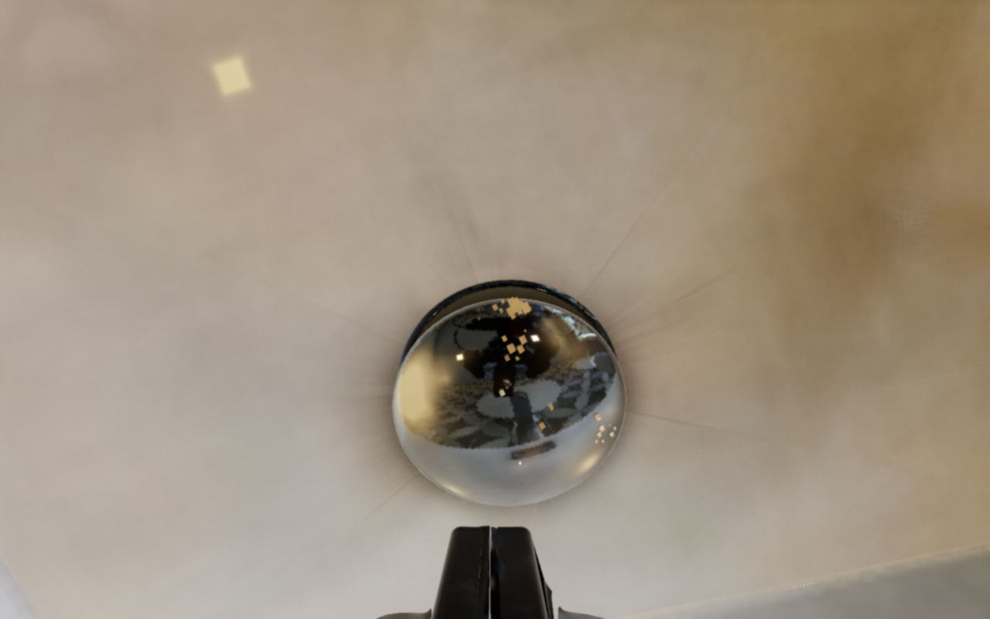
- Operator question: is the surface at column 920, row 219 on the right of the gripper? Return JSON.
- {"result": true}
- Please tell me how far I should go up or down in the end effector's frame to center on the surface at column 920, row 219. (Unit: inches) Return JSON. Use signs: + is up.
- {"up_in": 2.9}
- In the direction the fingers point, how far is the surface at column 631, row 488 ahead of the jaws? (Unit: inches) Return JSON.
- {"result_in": 3.4}
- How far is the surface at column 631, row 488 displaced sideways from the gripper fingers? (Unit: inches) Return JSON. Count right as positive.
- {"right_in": 1.9}
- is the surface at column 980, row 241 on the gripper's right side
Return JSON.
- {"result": true}
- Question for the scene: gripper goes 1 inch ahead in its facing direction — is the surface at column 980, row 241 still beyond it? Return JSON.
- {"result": true}
